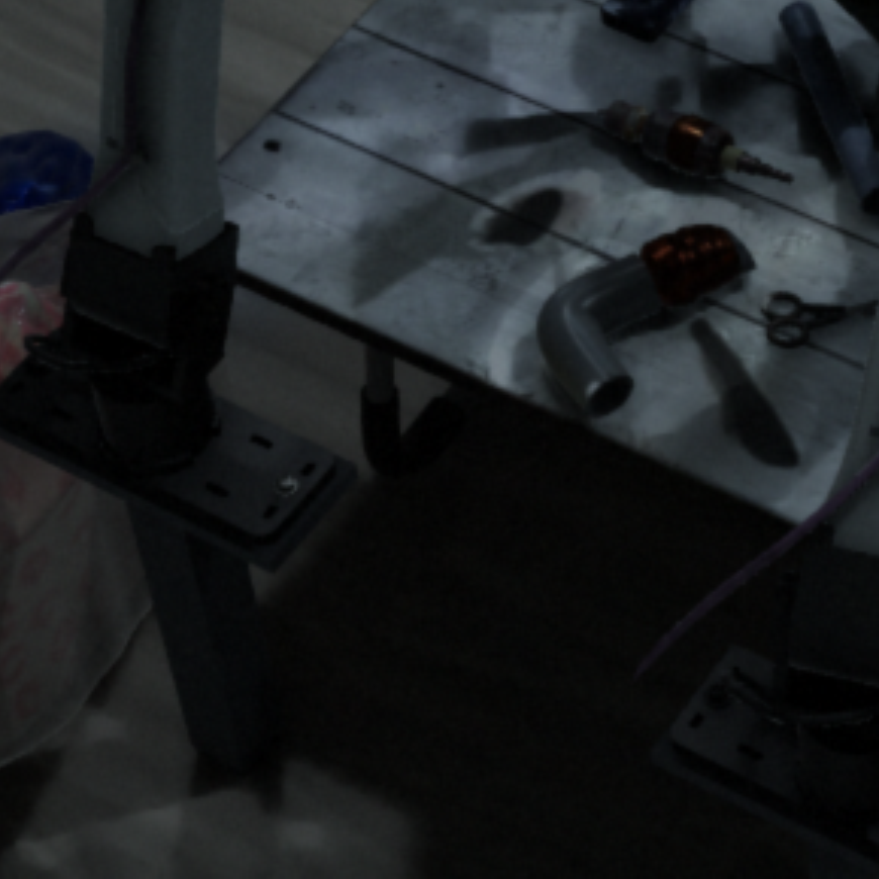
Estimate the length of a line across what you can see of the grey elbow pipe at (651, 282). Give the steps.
True size ≈ 13.3 cm
Edge pixels: (557, 379), (709, 224)
Apparent size = √((709 − 557)² + (379 − 224)²) = 217 px
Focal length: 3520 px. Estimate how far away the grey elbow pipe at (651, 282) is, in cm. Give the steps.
Depth = focal length × true size / apparent size = 3520 × 13.3 / 217 = 215.7 cm
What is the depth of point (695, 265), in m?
2.057
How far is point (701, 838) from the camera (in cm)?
218.3
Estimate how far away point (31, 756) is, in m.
2.220
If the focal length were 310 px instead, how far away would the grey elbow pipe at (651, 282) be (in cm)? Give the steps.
Depth = focal length × true size / apparent size = 310 × 13.3 / 217 = 19.0 cm
